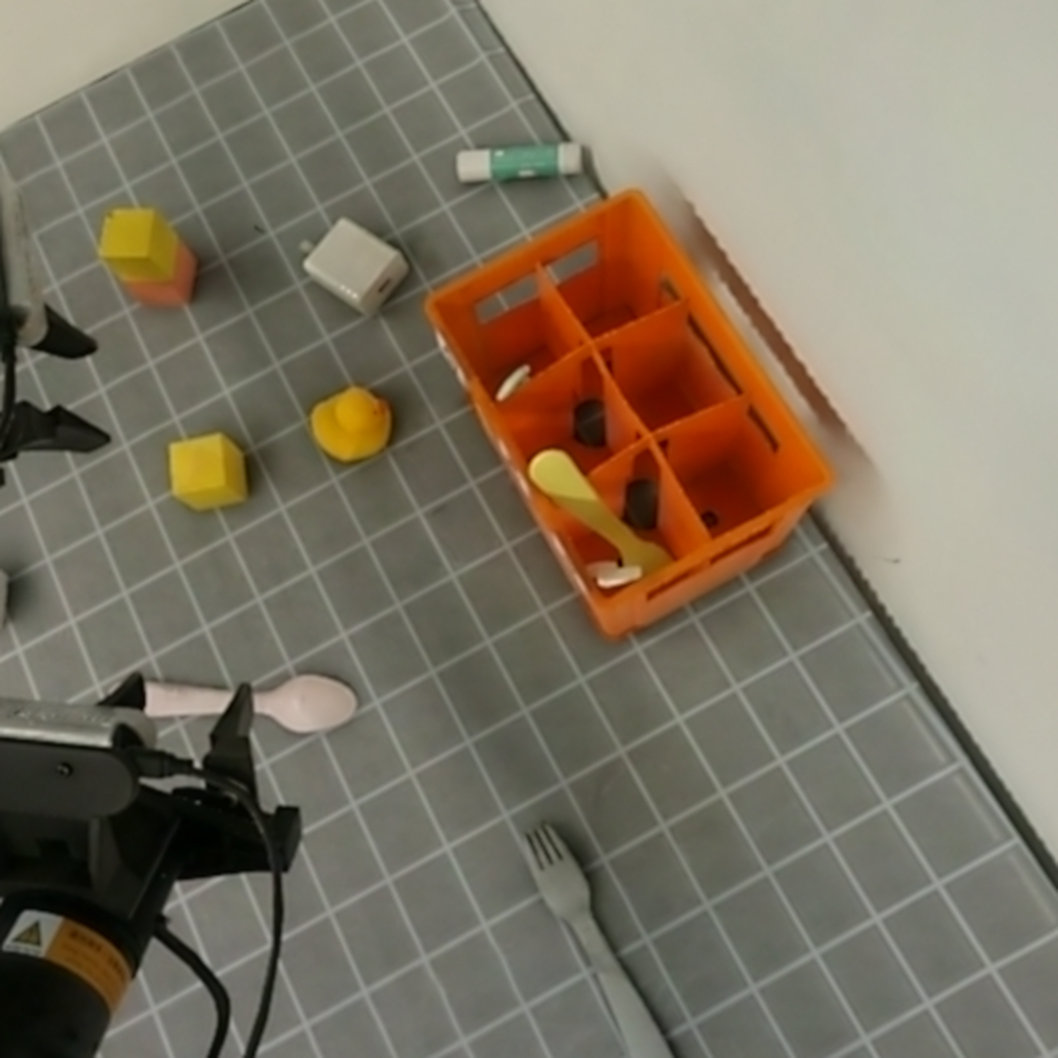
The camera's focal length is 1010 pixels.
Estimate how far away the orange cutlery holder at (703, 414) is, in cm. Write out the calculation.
Actual size ≈ 22.0 cm
Edge pixels: (537, 236), (731, 577)
Size in pixels = √((731 - 537)² + (577 - 236)²) = 392 px
Depth = focal length · actual size / size in pixels = 1010 · 22.0 / 392 = 56.7 cm
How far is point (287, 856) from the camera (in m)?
0.42
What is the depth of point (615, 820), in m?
0.59
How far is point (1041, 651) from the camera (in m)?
0.45
